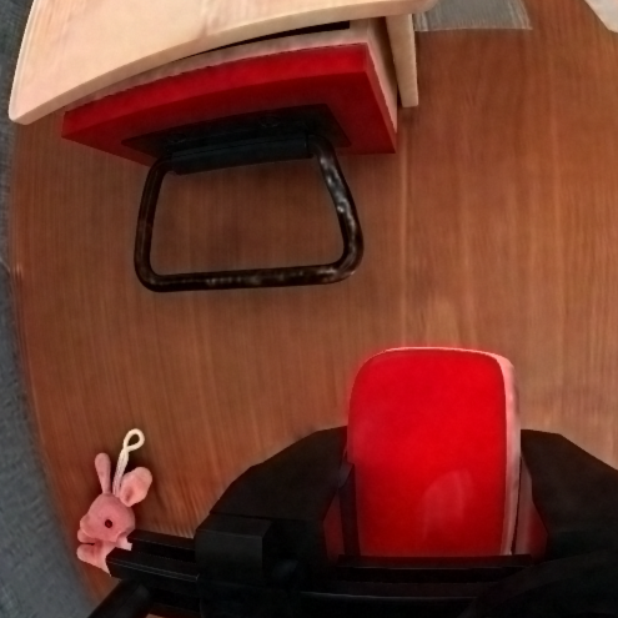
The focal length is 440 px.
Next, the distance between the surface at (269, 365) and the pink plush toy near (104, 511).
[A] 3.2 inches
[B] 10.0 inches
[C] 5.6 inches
C
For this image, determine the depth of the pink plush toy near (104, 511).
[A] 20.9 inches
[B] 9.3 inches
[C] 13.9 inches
B
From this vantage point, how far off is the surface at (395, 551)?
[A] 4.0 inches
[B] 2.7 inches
B
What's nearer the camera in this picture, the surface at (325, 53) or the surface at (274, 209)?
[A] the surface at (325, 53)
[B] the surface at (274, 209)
A
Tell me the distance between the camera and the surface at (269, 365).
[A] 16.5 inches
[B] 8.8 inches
B
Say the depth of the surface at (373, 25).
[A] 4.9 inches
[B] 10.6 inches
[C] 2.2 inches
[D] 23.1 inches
A
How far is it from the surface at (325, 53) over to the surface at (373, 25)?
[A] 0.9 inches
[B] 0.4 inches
A
